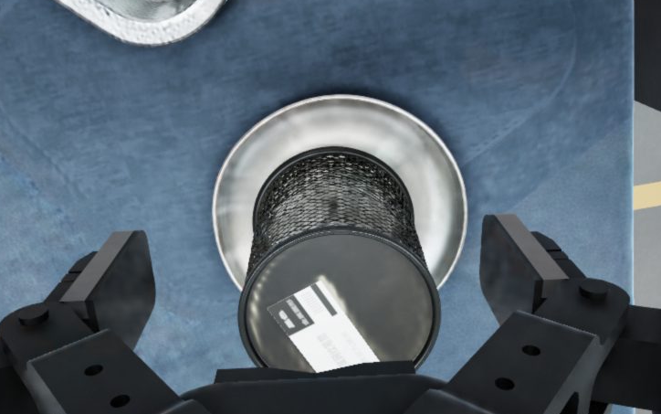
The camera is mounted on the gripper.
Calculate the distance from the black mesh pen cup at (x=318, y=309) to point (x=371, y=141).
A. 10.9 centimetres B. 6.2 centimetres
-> A.
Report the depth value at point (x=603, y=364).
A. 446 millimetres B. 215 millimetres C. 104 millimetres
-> C.
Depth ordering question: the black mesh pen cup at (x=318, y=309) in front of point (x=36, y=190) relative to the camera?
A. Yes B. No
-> A.
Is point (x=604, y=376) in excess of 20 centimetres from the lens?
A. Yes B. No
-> B.
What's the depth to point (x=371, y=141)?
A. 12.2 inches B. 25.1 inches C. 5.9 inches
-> A.
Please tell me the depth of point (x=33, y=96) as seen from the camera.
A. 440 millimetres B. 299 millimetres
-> B.
